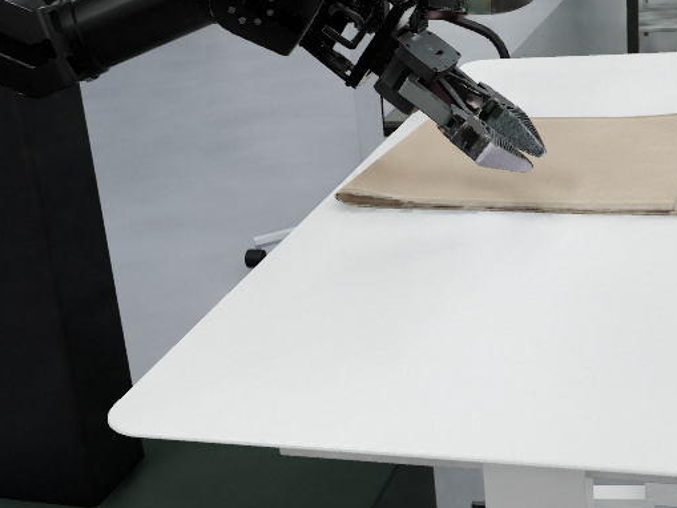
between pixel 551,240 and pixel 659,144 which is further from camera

Pixel 659,144.

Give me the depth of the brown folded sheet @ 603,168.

About 1.29 meters.

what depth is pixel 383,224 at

About 1.22 meters.

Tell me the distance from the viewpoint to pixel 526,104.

About 1.61 meters.

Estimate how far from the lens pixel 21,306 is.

About 1.57 meters.

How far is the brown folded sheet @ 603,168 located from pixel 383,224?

About 0.25 meters.

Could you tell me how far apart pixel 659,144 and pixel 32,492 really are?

About 0.95 meters.

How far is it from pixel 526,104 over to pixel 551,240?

About 0.52 meters.

